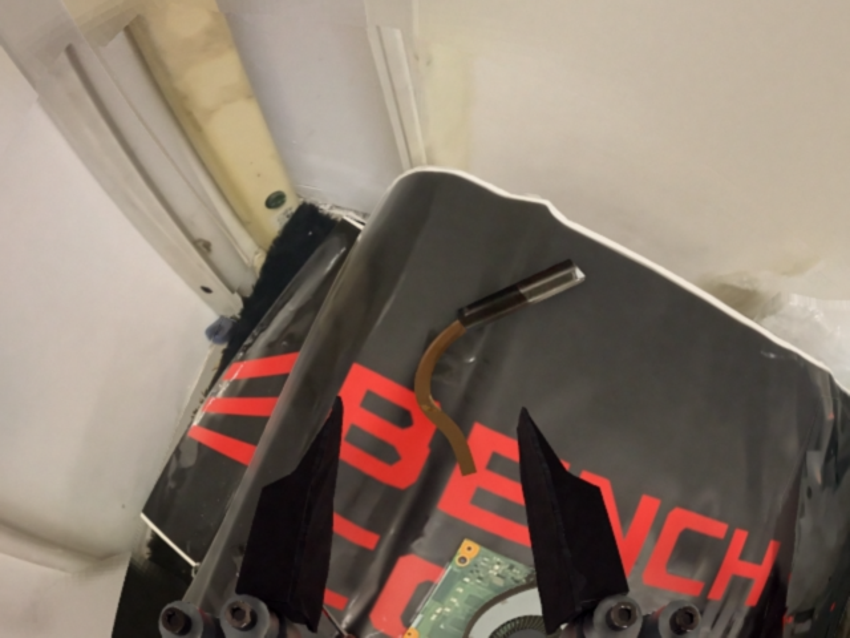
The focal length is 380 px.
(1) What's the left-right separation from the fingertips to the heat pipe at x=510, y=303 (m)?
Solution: 0.047 m right
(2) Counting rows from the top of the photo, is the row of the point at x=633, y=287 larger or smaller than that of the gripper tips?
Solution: smaller
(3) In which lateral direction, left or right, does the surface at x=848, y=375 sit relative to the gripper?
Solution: right
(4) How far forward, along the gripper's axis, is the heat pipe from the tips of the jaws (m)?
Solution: about 0.105 m
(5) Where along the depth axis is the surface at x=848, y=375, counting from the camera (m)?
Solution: about 0.205 m
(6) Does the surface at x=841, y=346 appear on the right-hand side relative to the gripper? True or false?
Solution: true
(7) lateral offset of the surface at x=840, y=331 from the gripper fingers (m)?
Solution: 0.362 m right
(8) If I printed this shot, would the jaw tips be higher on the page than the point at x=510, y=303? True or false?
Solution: false
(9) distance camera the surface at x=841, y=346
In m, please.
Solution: about 0.199 m
